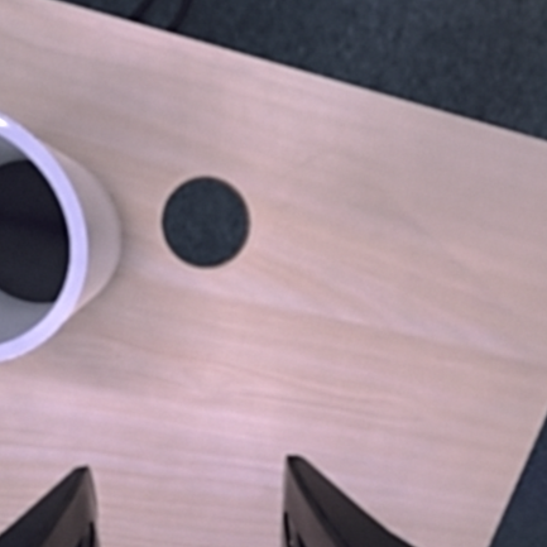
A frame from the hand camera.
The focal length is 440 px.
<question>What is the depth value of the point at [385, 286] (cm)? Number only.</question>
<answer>27.1</answer>
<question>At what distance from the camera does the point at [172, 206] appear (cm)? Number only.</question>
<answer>83.0</answer>
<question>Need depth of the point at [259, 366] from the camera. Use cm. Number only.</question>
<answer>26.0</answer>
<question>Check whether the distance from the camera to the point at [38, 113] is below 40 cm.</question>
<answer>yes</answer>
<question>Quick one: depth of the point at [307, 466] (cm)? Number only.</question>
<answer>8.8</answer>
